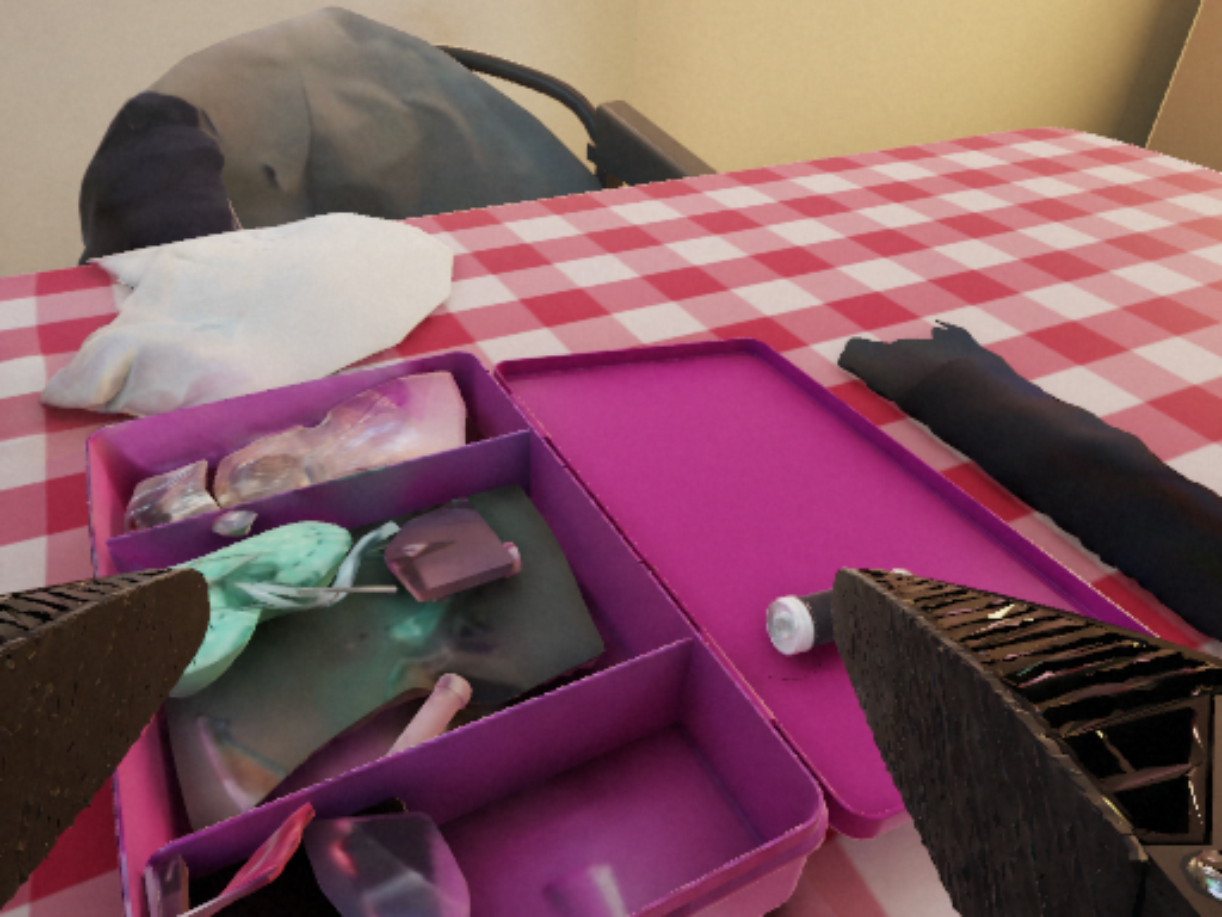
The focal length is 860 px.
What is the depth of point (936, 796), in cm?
9.3
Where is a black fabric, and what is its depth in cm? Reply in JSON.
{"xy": [1111, 495], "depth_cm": 39.3}
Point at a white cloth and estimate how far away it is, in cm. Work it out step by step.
Pixel: (342, 271)
Edges: (81, 345), (450, 271)
Size in the image = √((450 − 81)² + (345 − 271)²) = 376 px
Actual size ≈ 22.6 cm
Distance = focal length × actual size / size in the image = 860 × 22.6 / 376 = 51.7 cm
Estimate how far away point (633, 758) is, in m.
0.294
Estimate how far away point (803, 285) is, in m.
0.610
